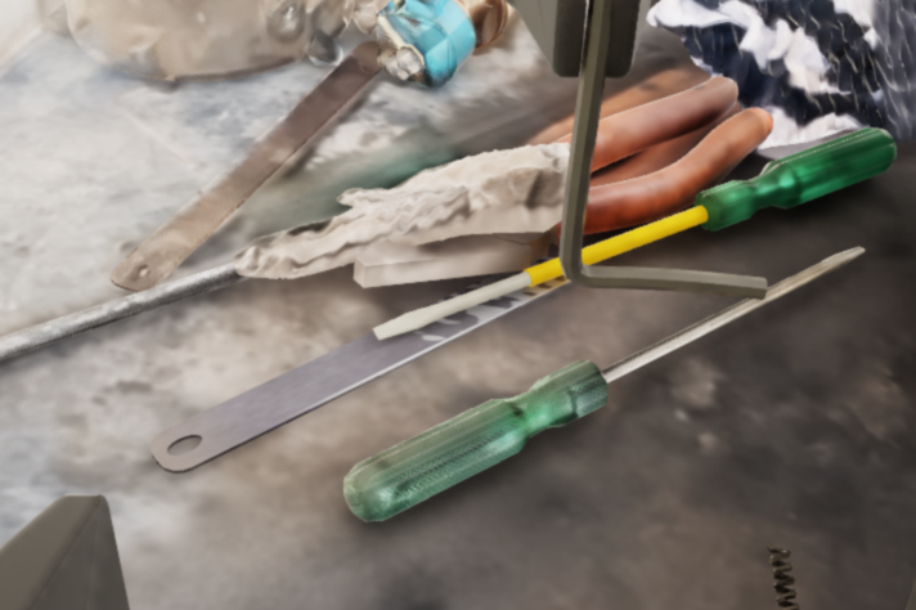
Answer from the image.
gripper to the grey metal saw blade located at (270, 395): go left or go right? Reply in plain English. Pretty sure it's left.
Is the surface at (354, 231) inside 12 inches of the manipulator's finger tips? No
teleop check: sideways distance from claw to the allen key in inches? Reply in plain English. About 0.6 inches to the right, I think.
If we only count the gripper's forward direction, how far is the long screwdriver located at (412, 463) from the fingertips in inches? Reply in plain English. It's 9.2 inches.
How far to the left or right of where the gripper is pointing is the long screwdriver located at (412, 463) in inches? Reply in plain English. From here, 0.4 inches to the left.
